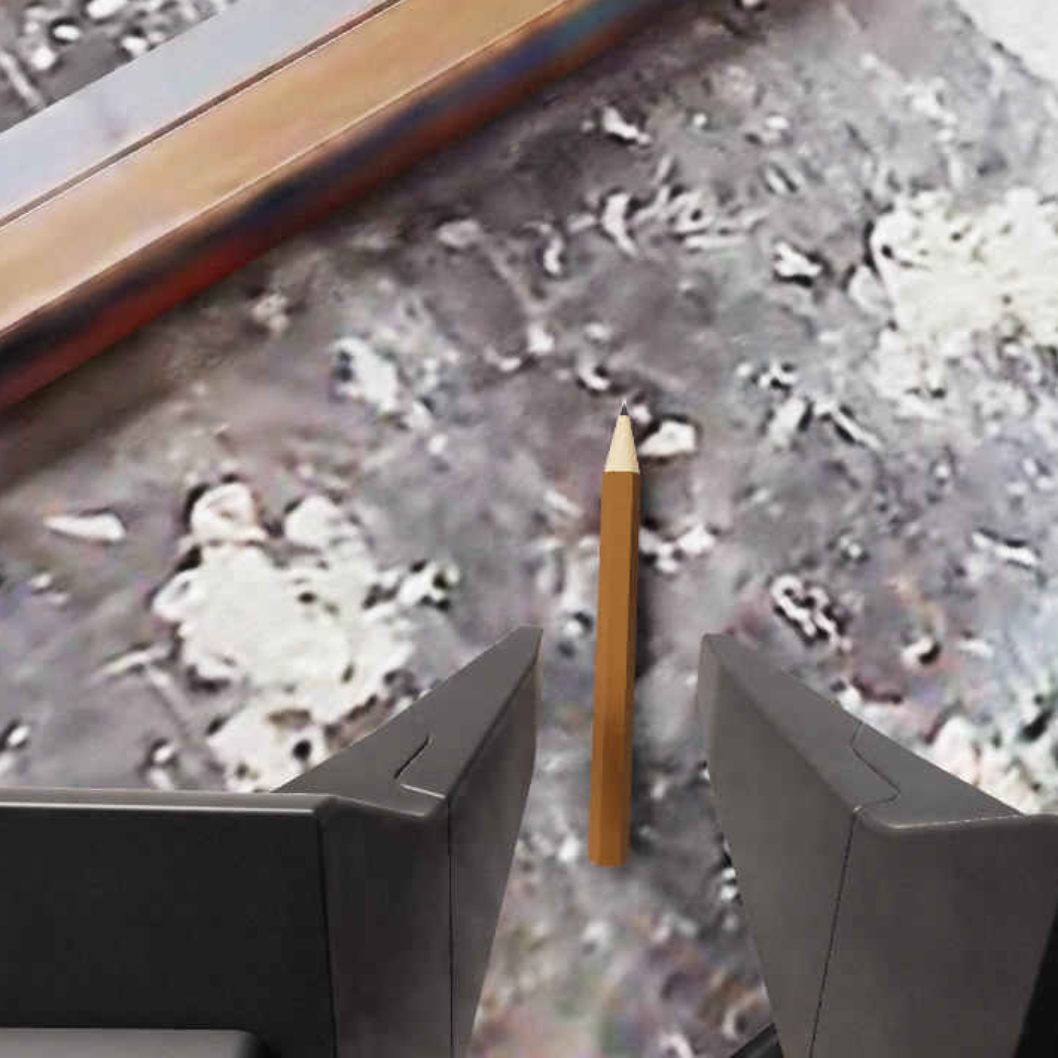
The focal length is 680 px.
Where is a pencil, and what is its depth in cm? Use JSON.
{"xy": [627, 506], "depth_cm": 12.6}
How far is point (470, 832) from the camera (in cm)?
6.5
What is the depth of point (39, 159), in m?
0.115
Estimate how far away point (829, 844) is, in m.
0.063
